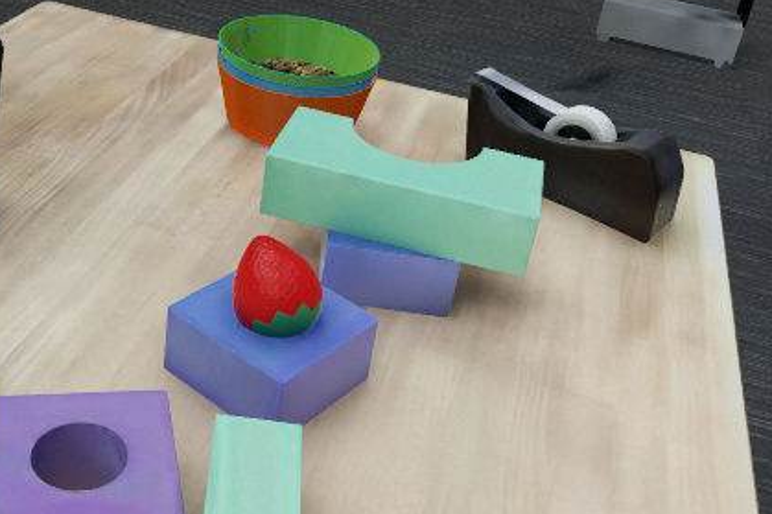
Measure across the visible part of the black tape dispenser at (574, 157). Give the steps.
True size ≈ 15.2 cm
Edge pixels: (466, 116), (677, 197)
Size in the image = √((677 - 466)² + (197 - 116)²) = 226 px
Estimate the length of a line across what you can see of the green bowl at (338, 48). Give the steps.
True size ≈ 11.9 cm
Edge pixels: (219, 42), (379, 60)
Size in the image = √((379 - 219)² + (60 - 42)²) = 161 px
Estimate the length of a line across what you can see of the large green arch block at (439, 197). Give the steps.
True size ≈ 15.1 cm
Edge pixels: (265, 158), (539, 220)
Size in the image = √((539 - 265)² + (220 - 158)²) = 281 px
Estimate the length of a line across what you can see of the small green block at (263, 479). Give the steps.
True size ≈ 3.6 cm
Edge pixels: (208, 478), (299, 481)
Size in the image = √((299 - 208)² + (481 - 478)²) = 91 px
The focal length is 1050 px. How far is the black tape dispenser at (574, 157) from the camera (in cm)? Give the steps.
Distance from the camera = focal length · true size / size in the image = 1050 · 15.2 / 226 = 70.6 cm
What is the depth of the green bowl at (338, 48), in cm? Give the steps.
Distance from the camera = focal length · true size / size in the image = 1050 · 11.9 / 161 = 77.6 cm
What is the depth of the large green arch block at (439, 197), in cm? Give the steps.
Distance from the camera = focal length · true size / size in the image = 1050 · 15.1 / 281 = 56.4 cm
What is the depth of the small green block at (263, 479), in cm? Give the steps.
Distance from the camera = focal length · true size / size in the image = 1050 · 3.6 / 91 = 41.5 cm
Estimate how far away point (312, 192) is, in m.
0.581
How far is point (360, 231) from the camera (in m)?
0.583
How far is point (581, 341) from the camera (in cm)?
58.8
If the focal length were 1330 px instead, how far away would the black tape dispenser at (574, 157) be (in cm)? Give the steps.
Distance from the camera = focal length · true size / size in the image = 1330 · 15.2 / 226 = 89.5 cm
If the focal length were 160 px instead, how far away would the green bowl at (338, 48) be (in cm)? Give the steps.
Distance from the camera = focal length · true size / size in the image = 160 · 11.9 / 161 = 11.8 cm
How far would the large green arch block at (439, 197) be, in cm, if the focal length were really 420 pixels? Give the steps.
Distance from the camera = focal length · true size / size in the image = 420 · 15.1 / 281 = 22.6 cm
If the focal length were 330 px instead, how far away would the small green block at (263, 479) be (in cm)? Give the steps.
Distance from the camera = focal length · true size / size in the image = 330 · 3.6 / 91 = 13.1 cm
